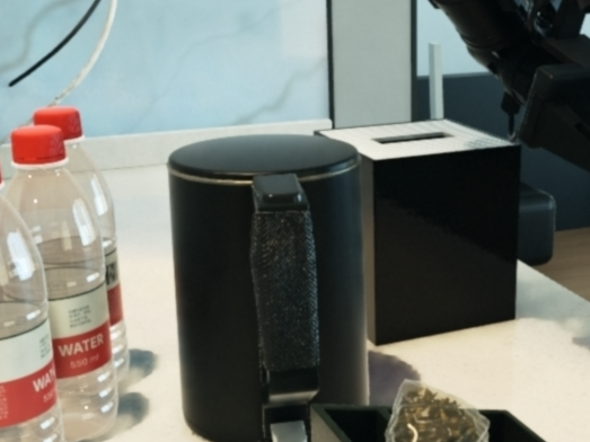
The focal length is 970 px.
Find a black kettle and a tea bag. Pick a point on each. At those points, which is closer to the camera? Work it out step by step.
Black kettle: pixel (302, 211), depth: about 52.6 cm
Tea bag: pixel (448, 438), depth: about 38.6 cm
Comparison: 38.6 < 52.6
Closer: tea bag
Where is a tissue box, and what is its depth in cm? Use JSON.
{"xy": [464, 141], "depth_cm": 78.8}
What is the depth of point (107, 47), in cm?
132.3
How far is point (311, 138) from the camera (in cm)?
65.1
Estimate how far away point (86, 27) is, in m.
1.305
